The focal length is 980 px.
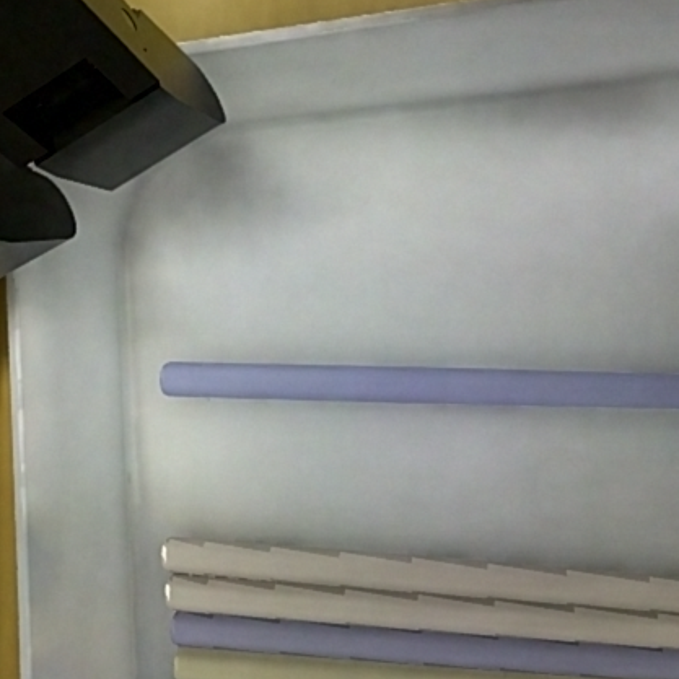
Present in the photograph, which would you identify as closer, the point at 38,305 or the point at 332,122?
the point at 38,305

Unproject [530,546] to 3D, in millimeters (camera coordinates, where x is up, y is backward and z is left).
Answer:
(-43, -217, -40)

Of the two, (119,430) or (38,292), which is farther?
(119,430)

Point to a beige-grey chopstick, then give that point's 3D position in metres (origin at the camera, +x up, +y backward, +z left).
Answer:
[246,603], at (-0.058, -0.221, 0.021)

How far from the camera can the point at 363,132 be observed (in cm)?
22.3

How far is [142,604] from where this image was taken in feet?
0.770

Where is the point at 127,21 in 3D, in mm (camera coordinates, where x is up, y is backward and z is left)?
(50, -150, 33)

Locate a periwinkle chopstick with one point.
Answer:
(619, 385)

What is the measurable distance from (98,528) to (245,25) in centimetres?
12.3

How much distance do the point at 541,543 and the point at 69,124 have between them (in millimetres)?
131

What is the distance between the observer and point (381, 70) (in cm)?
20.1

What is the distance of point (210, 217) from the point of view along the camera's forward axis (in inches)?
9.05

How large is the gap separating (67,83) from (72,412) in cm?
8.6

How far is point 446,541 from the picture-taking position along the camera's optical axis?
22.0cm

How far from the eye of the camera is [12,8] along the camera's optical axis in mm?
131

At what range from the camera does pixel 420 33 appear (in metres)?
0.185

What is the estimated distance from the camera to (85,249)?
220 mm

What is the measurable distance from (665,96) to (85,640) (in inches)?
6.67
